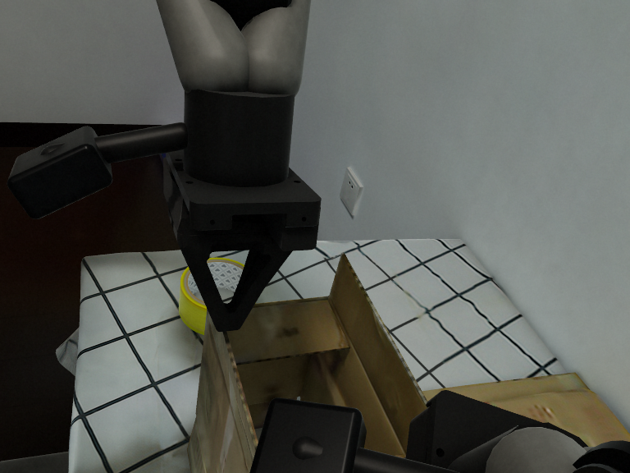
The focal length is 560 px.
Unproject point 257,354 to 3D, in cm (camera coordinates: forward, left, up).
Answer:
(41.5, 4.2, -8.7)

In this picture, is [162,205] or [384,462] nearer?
[384,462]

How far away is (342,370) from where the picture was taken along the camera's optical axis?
45.6 cm

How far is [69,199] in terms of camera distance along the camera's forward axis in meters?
0.26

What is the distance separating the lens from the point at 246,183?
28.1 centimetres

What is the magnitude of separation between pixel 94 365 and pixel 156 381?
0.227 feet

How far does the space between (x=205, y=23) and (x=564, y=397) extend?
61.0 centimetres

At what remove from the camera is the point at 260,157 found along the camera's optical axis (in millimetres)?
279

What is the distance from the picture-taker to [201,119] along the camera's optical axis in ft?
0.89

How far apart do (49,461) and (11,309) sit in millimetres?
577

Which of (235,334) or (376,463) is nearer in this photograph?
(376,463)

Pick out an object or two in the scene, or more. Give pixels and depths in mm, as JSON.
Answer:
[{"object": "wall power outlet", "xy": [352, 185], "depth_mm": 1302}]

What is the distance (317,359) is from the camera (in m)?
0.51

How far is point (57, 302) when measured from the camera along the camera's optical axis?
135.5 centimetres

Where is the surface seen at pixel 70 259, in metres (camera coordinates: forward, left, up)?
(1.479, 0.648, -0.060)

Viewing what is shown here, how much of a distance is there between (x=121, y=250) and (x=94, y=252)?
0.07 m

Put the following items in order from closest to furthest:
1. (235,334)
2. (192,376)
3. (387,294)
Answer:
1. (235,334)
2. (192,376)
3. (387,294)

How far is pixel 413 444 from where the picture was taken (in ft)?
0.91
